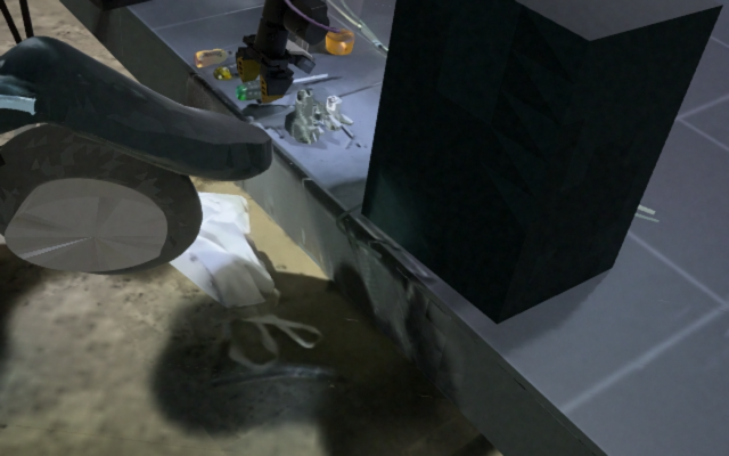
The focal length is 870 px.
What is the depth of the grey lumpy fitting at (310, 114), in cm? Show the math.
Actual size ≈ 11.3 cm
Opposite edges: (284, 127), (341, 100)
Size in the image = √((341 - 284)² + (127 - 100)²) = 63 px
Distance from the camera = focal length · actual size / size in the image = 870 · 11.3 / 63 = 156.0 cm
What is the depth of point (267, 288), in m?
1.418
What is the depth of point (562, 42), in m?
0.991
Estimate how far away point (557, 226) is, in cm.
117.8
